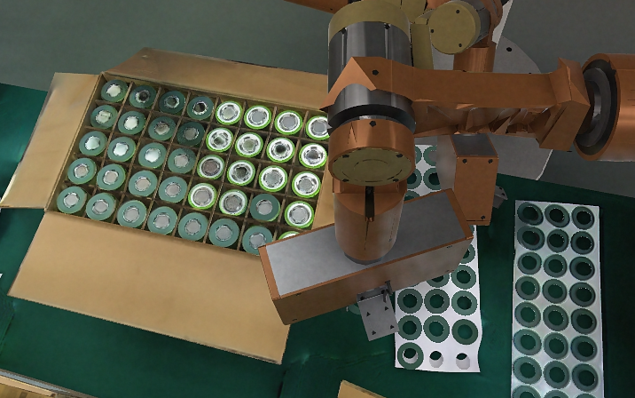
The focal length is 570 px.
1. How far into the scene is the battery cells at column 185, row 131, counting from the camera?
[A] 115.7 centimetres [B] 38.8 centimetres [C] 67.0 centimetres [D] 22.5 centimetres
C
2. Give an estimate of the distance between the battery cells at column 185, row 131 and the green sticker strip at column 541, row 322.
[A] 115.1 centimetres [B] 75.0 centimetres [C] 31.9 centimetres [D] 48.9 centimetres
D
3. Which sits further from the lens, the surface at column 278, row 264 or the green sticker strip at column 541, row 322?
[A] the surface at column 278, row 264 [B] the green sticker strip at column 541, row 322
B
